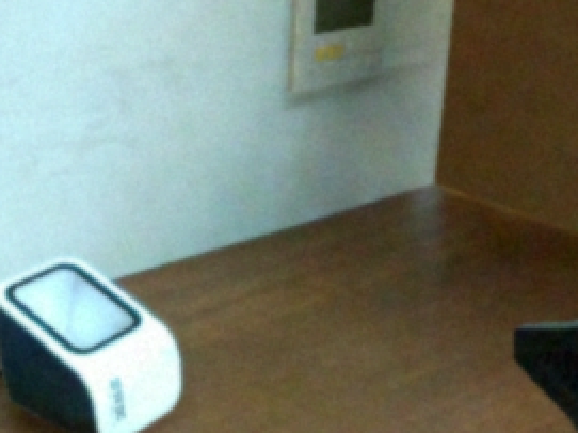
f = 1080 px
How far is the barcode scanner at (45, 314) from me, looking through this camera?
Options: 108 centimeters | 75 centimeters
75 centimeters
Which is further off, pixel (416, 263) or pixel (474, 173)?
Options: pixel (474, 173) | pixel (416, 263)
pixel (474, 173)
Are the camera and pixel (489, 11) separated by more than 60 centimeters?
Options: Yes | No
Yes
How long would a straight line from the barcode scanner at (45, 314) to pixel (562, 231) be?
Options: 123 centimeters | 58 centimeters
58 centimeters
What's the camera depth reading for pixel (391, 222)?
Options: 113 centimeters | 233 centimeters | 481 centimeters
113 centimeters
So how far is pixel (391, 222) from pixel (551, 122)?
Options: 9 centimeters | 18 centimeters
18 centimeters
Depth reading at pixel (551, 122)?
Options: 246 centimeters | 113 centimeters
113 centimeters
